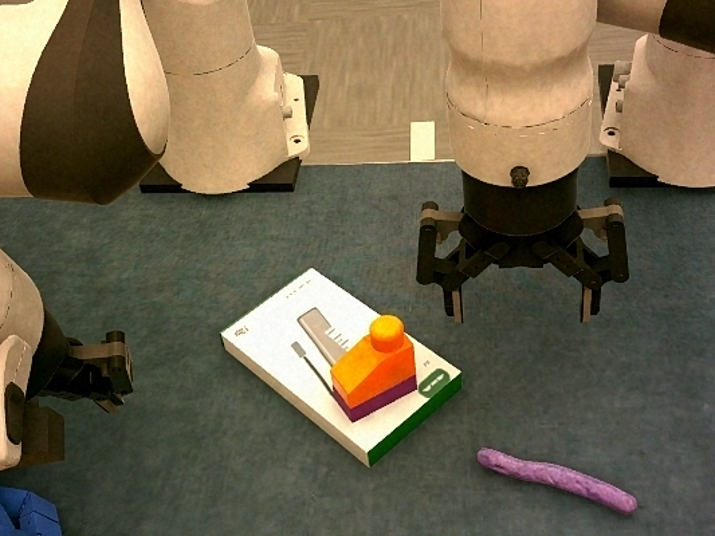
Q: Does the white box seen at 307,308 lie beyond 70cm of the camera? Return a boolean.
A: True
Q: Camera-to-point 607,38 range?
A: Around 256.1cm
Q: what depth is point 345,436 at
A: Around 82.0cm
